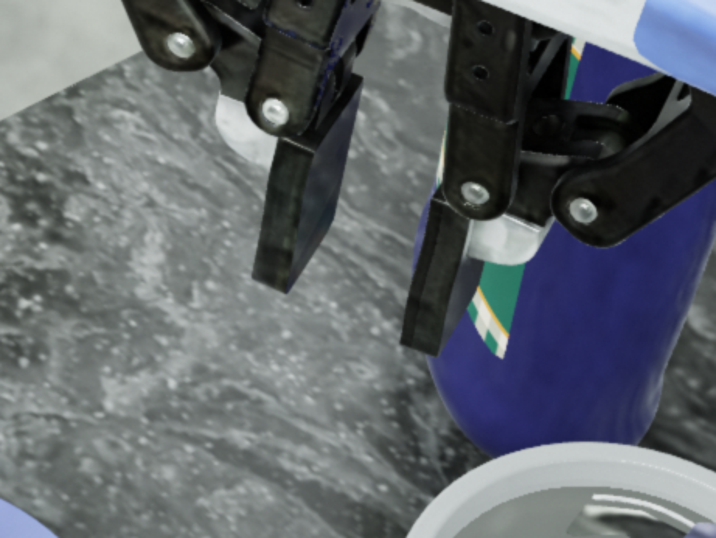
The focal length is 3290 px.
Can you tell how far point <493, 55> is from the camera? In camera coordinates, point <493, 55> has a depth of 51.0 centimetres.
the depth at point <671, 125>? In camera coordinates, point <671, 125> has a depth of 51.1 centimetres.
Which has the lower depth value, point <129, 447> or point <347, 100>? Of point <129, 447> and point <347, 100>, the one in front from the camera's view is point <347, 100>.
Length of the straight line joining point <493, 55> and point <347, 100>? The straight-line distance between point <493, 55> and point <347, 100> is 5.4 centimetres.
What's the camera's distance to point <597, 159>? Point <597, 159> sits 53.1 centimetres from the camera.
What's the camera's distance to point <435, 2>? Point <435, 2> has a depth from the camera of 51.7 centimetres.
